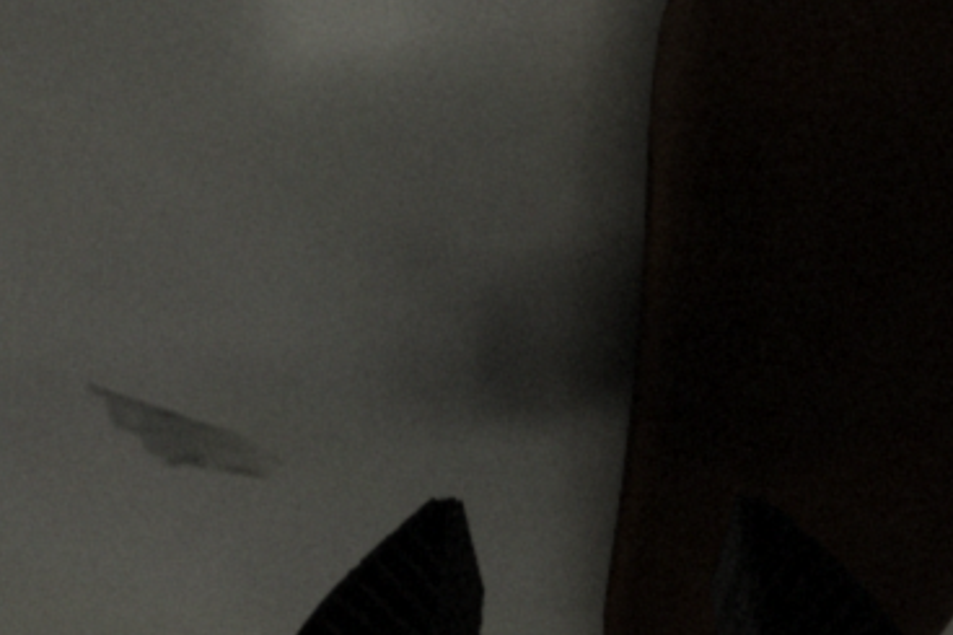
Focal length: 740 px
Check: pixel <690, 410> lies to the left of the end effector? Reply YES or NO.
=> NO.
how far is pixel <760, 47> off the gripper centerline, left or right? Give it in m. Use signs: + is left.
=> -0.021
How far is pixel <760, 47> in front of your fingers, counting only the direction they point? Give it in m.
=> 0.024
